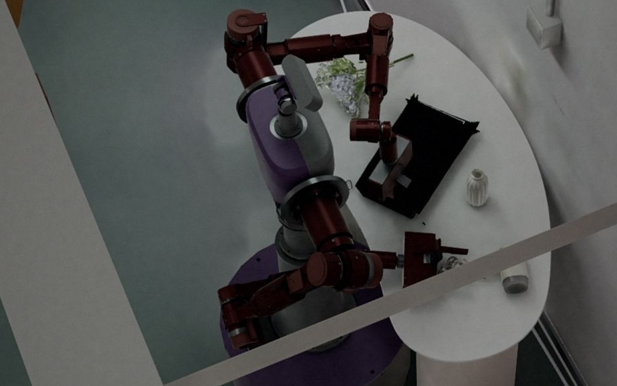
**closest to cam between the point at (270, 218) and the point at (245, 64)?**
the point at (245, 64)

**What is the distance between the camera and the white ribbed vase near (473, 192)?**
4.32 m

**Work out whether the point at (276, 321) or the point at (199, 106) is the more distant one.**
the point at (199, 106)

